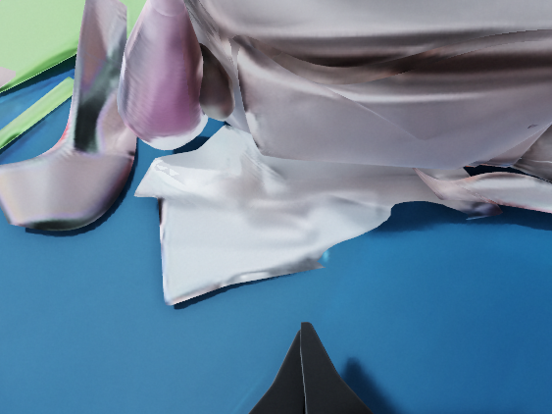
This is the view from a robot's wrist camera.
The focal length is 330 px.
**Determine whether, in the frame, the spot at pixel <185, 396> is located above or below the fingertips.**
In the frame, the spot at pixel <185, 396> is below the fingertips.

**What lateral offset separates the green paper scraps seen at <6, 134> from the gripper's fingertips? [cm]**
About 20.4cm left, I think.

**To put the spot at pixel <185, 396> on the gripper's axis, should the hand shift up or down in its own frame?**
Move the gripper down.

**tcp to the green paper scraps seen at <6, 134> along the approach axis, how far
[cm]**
Approximately 14.0cm.

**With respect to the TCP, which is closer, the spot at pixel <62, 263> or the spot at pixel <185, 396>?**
That's the spot at pixel <185, 396>.

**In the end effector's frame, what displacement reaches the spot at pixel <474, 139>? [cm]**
Looks like 6.5cm right, 5.8cm up and 4.4cm forward.

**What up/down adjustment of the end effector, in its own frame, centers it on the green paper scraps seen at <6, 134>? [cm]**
Move the gripper 4.3cm up.

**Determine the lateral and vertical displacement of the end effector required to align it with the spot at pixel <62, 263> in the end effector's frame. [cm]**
Shift 13.3cm left and 1.6cm down.

